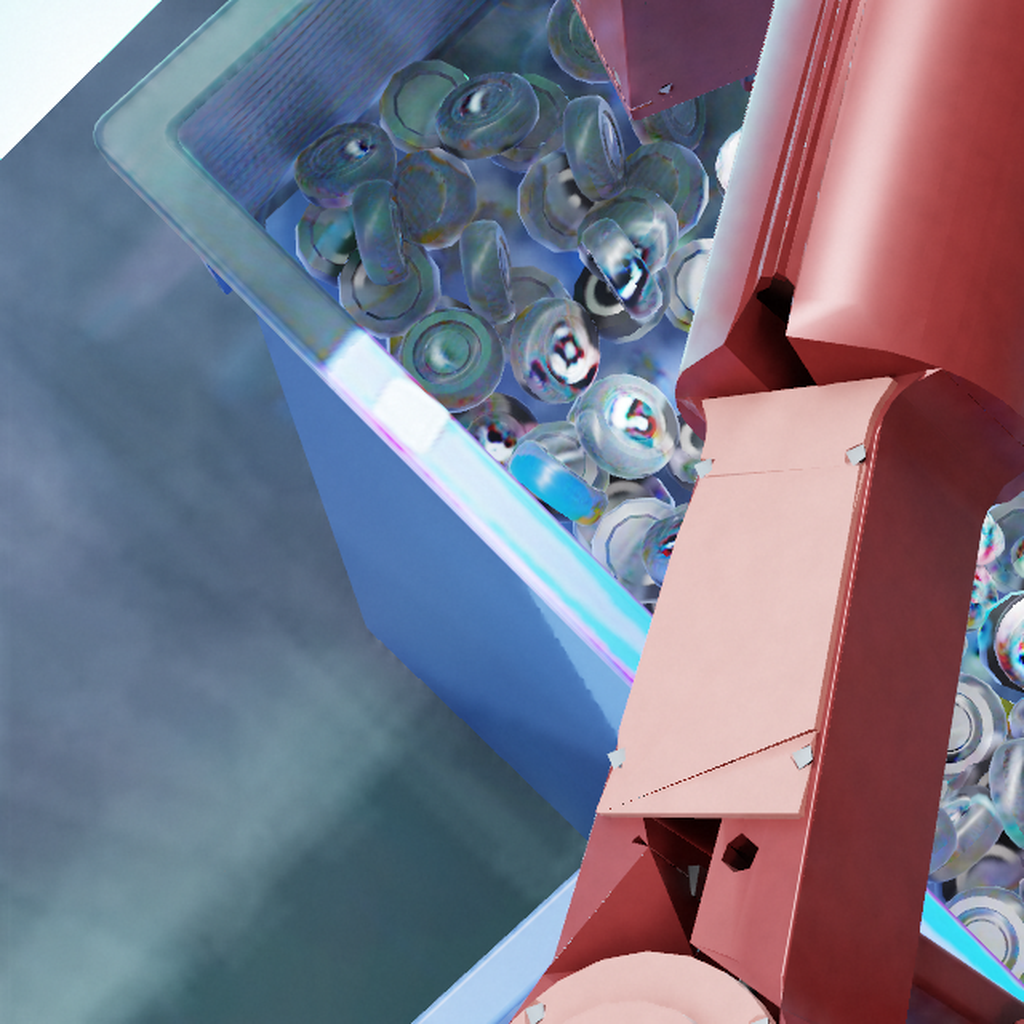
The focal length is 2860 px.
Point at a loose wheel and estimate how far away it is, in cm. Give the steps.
Position in the image: (610, 420)
Opposite edges: (589, 388), (665, 464)
Apparent size = √((665 - 589)² + (464 - 388)²) = 107 px
Actual size ≈ 3.4 cm
Depth = focal length × actual size / apparent size = 2860 × 3.4 / 107 = 90.9 cm
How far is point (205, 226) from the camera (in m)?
0.862
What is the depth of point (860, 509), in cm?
42.7
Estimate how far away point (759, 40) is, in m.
0.728
